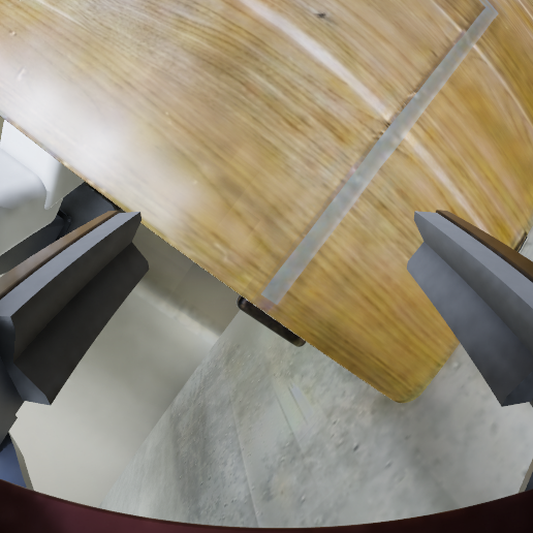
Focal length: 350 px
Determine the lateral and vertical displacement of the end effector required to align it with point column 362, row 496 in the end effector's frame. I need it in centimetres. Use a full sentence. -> To line the gripper up with point column 362, row 496 in its own frame, it should move 9.2 cm to the right and 33.7 cm down.
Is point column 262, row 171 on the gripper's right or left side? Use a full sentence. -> With the gripper as reference, point column 262, row 171 sits to the left.
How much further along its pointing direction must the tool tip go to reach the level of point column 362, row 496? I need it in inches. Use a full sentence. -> Moving straight along its axis, the tool tip reaches the level of point column 362, row 496 after 3.3 in.
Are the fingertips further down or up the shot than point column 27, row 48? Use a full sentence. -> In the shot, the fingertips appear further down.
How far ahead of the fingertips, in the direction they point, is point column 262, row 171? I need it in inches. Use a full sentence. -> Along the tool axis, point column 262, row 171 sits beyond the tool tip by 7.1 in.
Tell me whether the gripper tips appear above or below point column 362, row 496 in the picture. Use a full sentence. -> The gripper tips appear above point column 362, row 496 in the picture.
